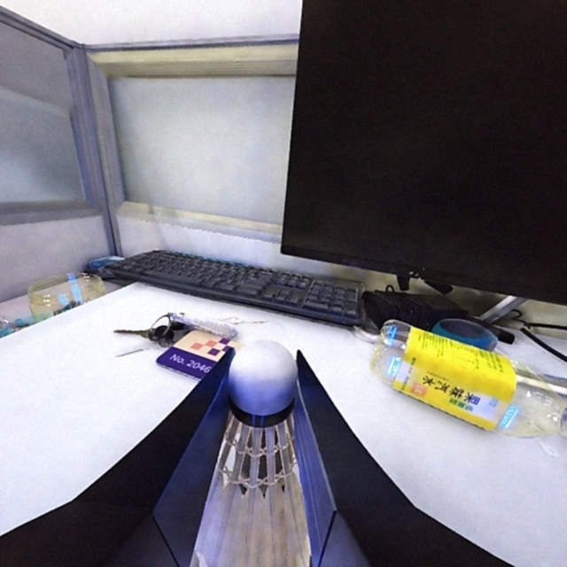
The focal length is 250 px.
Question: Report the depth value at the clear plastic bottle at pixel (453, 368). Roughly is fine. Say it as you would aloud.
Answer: twenty-one centimetres

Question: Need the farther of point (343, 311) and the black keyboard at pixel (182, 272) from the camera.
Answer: the black keyboard at pixel (182, 272)

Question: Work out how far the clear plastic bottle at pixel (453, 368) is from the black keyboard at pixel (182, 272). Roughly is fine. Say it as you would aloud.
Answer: forty centimetres

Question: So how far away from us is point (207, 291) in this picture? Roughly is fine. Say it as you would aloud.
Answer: thirty-eight centimetres

